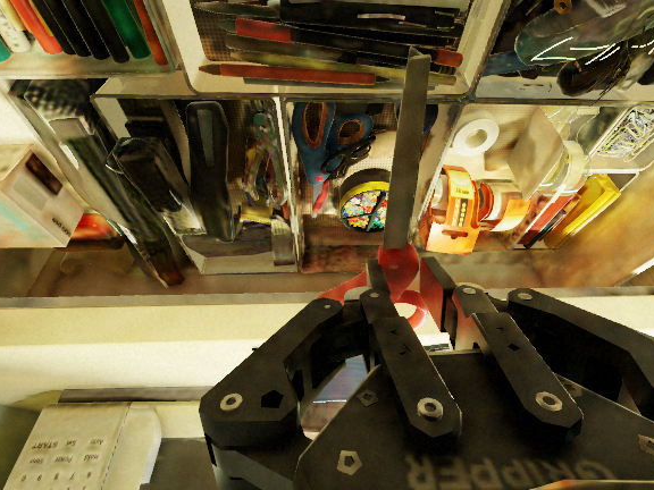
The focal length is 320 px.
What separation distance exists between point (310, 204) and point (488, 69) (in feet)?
0.833

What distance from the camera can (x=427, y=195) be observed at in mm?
361

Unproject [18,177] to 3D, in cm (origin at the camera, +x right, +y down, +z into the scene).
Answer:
(-27.4, -6.0, 29.9)

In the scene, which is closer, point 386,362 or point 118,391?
point 386,362

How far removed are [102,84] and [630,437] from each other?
37.9 cm

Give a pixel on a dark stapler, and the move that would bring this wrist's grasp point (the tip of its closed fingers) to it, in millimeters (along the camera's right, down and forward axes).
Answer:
[201, 148], offset (-161, -112, 156)

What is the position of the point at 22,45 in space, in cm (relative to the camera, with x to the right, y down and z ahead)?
(-23.0, -15.1, 25.4)

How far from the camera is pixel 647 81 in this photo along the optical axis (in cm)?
26.1

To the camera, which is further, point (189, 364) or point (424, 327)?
point (189, 364)

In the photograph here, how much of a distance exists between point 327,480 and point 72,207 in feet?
1.363

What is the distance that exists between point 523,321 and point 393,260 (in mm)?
58

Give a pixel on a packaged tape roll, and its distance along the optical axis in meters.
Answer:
[451, 192], 0.359 meters

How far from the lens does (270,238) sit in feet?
1.437

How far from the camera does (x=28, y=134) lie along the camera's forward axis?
29.7 centimetres

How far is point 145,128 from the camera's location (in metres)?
0.305

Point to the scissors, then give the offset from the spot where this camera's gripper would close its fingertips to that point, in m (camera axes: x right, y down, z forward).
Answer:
(404, 157), offset (-0.013, -0.044, -0.066)

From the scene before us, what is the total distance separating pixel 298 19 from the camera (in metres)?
0.227

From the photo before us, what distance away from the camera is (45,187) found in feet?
1.075

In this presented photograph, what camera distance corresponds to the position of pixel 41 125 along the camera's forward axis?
0.950 ft
